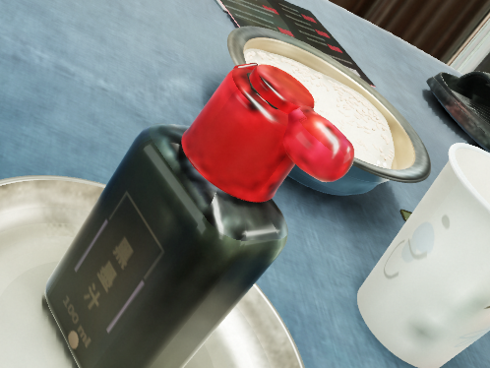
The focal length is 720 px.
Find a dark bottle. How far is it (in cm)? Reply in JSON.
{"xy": [120, 271], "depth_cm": 20.1}
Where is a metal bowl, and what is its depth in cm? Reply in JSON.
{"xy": [363, 174], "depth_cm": 37.4}
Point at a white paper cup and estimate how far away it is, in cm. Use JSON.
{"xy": [481, 217], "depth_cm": 27.8}
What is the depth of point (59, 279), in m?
0.223
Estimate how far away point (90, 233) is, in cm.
21.2
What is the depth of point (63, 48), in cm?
37.3
